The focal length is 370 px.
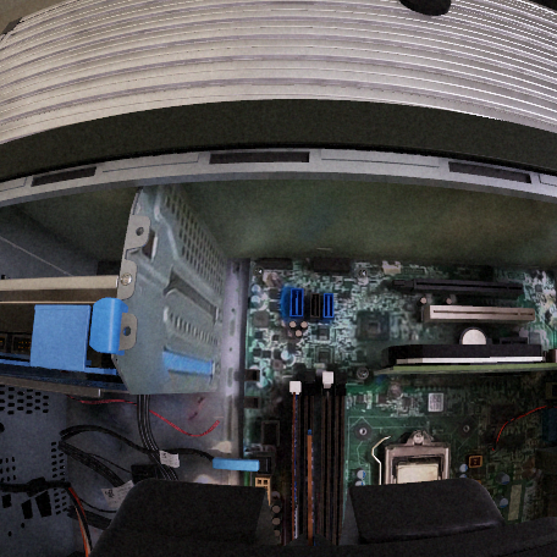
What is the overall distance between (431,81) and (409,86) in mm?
29

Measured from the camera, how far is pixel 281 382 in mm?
244

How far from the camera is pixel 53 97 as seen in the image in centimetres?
38.5

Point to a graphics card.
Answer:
[498, 357]

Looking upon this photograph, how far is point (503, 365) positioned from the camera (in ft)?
0.541

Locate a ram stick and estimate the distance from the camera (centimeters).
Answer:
(309, 452), 11.8 centimeters

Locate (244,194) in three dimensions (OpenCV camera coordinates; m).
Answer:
(-0.017, -0.042, 0.187)

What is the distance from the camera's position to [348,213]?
201mm

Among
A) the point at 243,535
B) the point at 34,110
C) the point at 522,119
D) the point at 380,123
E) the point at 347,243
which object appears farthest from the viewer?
the point at 34,110

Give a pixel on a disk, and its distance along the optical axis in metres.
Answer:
[76,351], 0.116 metres

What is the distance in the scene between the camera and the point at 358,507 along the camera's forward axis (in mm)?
39

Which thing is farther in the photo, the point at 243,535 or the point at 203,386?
the point at 203,386

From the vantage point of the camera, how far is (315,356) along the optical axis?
24.7cm

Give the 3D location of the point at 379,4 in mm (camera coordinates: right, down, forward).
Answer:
(115, -357, 381)

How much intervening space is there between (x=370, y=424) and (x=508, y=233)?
0.508 feet

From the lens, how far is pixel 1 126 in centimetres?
38.6

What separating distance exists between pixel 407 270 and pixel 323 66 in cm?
24.0

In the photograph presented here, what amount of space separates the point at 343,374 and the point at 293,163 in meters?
0.147

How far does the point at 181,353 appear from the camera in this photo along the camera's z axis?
0.180m

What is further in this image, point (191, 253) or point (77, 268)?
point (77, 268)
